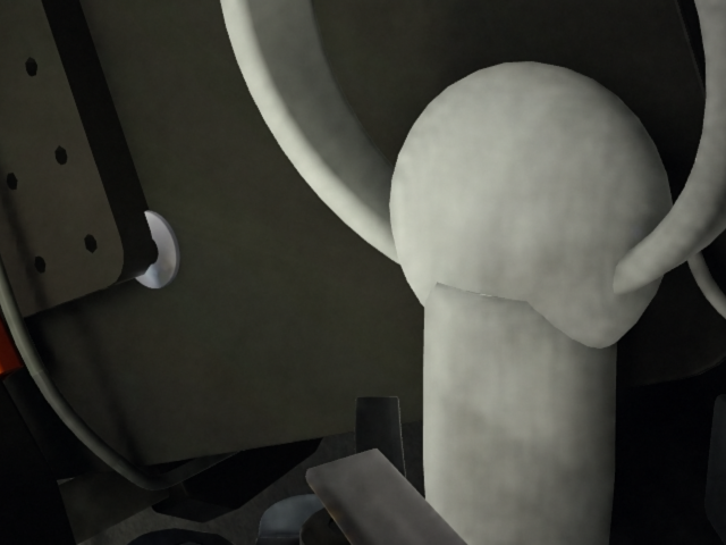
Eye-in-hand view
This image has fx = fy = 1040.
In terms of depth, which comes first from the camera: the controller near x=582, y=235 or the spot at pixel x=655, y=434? Going with the controller near x=582, y=235.
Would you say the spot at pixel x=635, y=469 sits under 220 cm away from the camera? yes
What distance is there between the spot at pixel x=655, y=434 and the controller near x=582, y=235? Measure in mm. ~1072 mm
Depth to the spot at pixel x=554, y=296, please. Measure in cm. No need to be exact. That's 17 cm.
